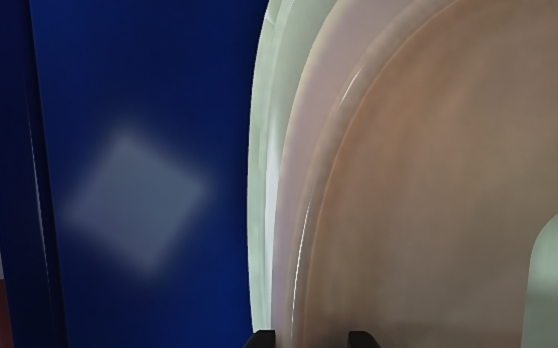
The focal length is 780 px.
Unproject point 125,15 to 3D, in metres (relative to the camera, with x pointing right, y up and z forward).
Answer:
(-0.030, 0.031, 0.154)

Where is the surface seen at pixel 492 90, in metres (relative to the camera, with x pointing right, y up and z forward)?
(0.029, 0.011, 0.105)

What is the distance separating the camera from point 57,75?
158 millimetres

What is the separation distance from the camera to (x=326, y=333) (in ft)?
0.362

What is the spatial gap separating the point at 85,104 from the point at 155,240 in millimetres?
32

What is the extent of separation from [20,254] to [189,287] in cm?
3.7

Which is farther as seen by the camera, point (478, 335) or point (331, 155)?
point (478, 335)

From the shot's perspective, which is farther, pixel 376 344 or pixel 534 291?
pixel 534 291

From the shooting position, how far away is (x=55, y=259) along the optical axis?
173 mm

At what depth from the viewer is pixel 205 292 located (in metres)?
0.172

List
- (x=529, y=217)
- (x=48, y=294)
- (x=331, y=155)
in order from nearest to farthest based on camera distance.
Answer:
(x=331, y=155) → (x=529, y=217) → (x=48, y=294)

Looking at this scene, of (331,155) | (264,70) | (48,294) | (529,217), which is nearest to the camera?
(331,155)

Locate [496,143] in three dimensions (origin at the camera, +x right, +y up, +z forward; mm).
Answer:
(31, 4, 109)

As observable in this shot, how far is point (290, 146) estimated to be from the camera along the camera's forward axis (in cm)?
10.9

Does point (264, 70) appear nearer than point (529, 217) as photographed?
No

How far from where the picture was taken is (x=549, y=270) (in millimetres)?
167

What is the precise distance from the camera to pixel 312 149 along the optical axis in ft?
0.311

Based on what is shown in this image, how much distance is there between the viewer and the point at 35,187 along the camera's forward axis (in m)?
0.166

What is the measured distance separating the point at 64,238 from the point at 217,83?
48 millimetres

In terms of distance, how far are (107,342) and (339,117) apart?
0.347 ft

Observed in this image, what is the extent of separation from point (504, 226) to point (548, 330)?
68 millimetres

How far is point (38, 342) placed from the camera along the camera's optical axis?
178mm
